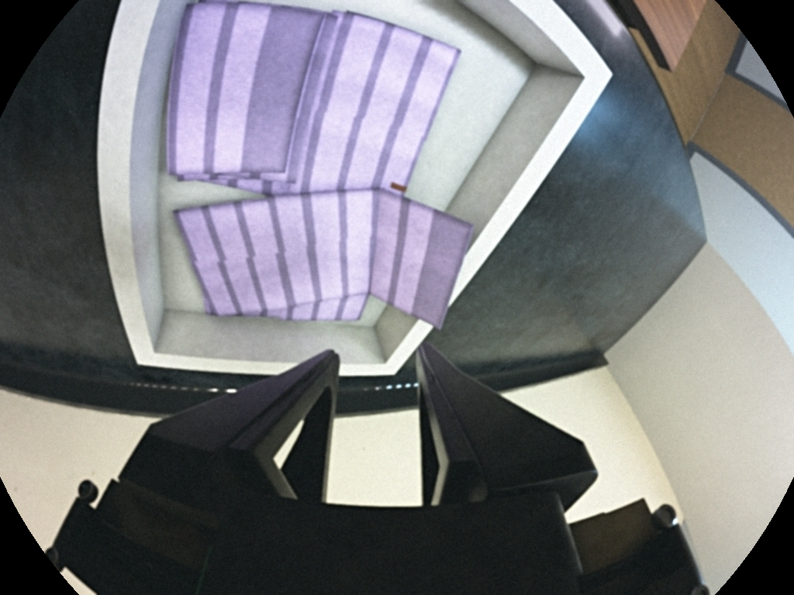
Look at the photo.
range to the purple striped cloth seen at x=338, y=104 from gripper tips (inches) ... 6
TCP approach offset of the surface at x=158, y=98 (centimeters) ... 6
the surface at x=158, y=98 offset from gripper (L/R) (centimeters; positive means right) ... -13
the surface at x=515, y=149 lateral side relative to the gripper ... right
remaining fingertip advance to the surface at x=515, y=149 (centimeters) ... 13
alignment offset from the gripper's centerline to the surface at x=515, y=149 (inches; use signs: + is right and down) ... [4, -3]
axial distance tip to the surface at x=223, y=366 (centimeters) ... 10
